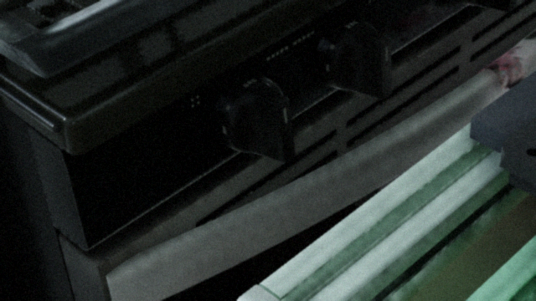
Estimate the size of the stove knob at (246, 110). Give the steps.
Real span ≈ 5.0 cm
Edge pixels: (216, 103), (292, 123)
Span in pixels = √((292 − 216)² + (123 − 103)²) = 79 px
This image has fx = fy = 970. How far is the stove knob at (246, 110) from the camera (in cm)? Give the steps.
Depth = focal length × real span / span in pixels = 970 × 5.0 / 79 = 61.4 cm
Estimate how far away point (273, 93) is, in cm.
60.5
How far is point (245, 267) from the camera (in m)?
0.717
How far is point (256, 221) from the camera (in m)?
0.650
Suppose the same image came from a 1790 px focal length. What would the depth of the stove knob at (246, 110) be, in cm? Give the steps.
Depth = focal length × real span / span in pixels = 1790 × 5.0 / 79 = 113.3 cm
